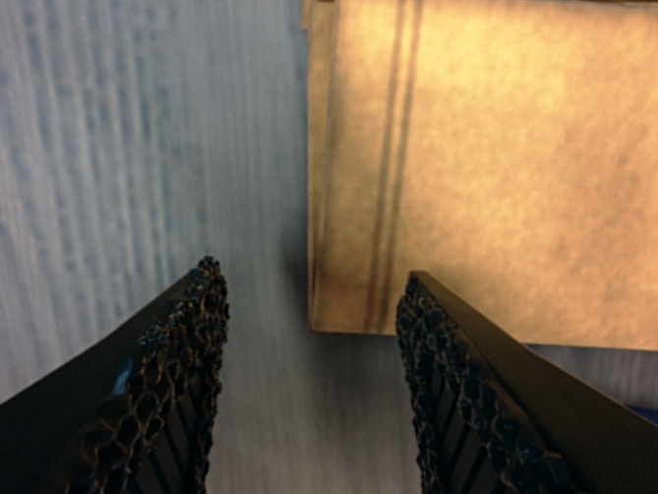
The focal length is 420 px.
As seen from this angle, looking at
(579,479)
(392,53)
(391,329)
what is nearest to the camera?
(579,479)

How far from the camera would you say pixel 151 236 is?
0.12m

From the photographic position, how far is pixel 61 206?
11.4 centimetres

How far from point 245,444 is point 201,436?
6.2 cm

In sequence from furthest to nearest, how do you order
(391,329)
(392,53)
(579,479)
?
(391,329), (392,53), (579,479)

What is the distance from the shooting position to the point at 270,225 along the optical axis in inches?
4.61

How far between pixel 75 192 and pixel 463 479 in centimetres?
11.4

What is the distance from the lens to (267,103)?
11.0 cm

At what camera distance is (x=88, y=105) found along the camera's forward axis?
109mm

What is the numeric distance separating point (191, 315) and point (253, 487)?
9.6 centimetres

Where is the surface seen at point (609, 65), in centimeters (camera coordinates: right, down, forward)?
(6.5, -4.2, 9.9)

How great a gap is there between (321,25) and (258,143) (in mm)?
33

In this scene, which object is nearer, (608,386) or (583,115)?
(583,115)

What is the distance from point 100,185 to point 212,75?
43 millimetres

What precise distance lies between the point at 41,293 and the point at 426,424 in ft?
0.36

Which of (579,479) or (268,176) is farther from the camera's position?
(268,176)

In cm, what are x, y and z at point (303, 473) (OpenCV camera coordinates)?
(-0.8, 7.1, 13.5)

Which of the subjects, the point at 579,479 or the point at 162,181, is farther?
the point at 162,181

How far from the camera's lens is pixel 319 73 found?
104mm

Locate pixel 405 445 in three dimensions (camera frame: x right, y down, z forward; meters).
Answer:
(0.024, 0.061, 0.134)

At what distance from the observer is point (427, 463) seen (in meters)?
0.08

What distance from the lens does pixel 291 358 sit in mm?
126

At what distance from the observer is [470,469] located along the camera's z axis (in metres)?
0.06
